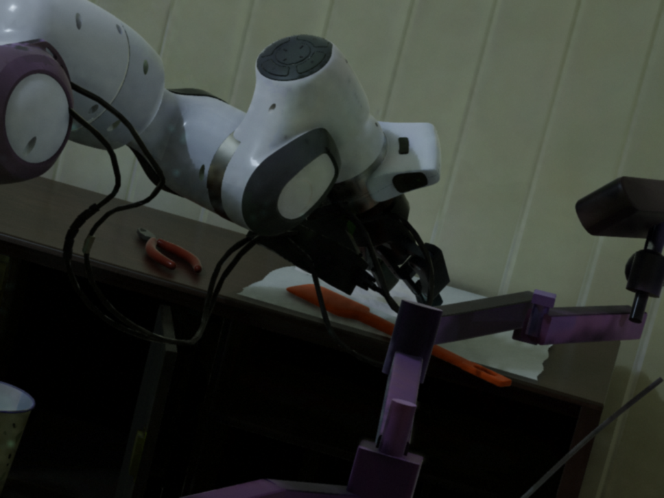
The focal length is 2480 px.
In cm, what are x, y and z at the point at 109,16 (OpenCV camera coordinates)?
(-18.2, -19.0, 203.1)

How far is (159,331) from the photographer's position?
2.36 metres

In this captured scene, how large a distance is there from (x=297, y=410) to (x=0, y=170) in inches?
27.72

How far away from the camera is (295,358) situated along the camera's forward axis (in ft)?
8.71

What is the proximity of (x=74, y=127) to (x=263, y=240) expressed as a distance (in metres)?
0.36

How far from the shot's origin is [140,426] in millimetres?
2352

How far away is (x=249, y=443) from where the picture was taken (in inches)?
105.66

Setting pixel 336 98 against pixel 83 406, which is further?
pixel 83 406

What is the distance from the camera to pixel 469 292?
2633mm

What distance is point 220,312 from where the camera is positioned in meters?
2.40

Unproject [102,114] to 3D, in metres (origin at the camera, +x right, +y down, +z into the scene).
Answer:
(-0.187, -0.110, 2.023)

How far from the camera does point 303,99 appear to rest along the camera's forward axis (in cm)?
221.1

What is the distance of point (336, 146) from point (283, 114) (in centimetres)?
6.5

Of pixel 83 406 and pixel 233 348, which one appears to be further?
pixel 83 406

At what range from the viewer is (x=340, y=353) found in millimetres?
2647

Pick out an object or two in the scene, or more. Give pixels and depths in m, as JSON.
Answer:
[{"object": "red pliers", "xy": [141, 234], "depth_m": 2.519}, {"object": "spatula", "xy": [346, 305], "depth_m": 2.425}]

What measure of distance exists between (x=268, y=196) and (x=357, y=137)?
116mm

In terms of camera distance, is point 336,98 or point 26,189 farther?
point 26,189
